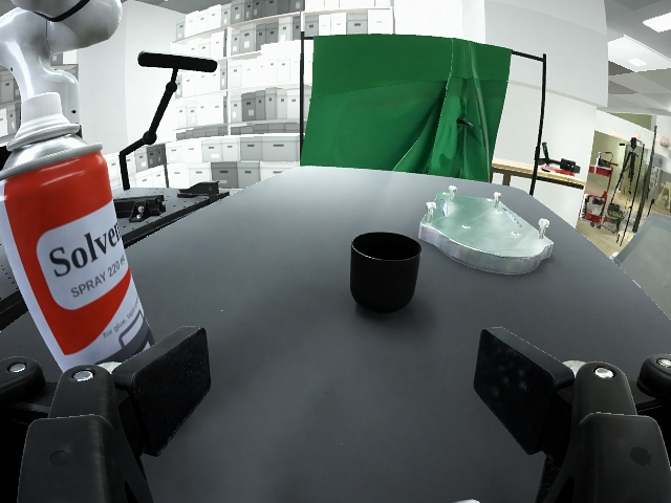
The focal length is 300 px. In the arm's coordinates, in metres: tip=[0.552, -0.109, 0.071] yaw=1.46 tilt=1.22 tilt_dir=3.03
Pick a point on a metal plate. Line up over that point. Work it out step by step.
Metal plate: pixel (484, 220)
Going straight down, the gripper lands at: (337, 445)
Error right in the picture ≈ 0.210 m
Error up in the picture ≈ 0.295 m
Picture right, in the arm's axes = (cos(yaw), sin(yaw)) = (cos(1.46), sin(1.46)) = (0.111, 0.994)
Picture up, in the arm's axes = (-sin(yaw), cos(yaw)) = (-0.994, 0.111)
Move = error right * picture right + error up * picture up = 0.210 * (0.111, 0.994) + 0.295 * (-0.994, 0.111) = (-0.270, 0.241) m
Goal = tip + move = (0.552, -0.109) + (-0.270, 0.241) = (0.282, 0.132) m
Length of the move = sqrt((-0.270)^2 + 0.241^2) = 0.362 m
Lined up before moving (within 0.02 m)? 0.362 >= 0.02, so no
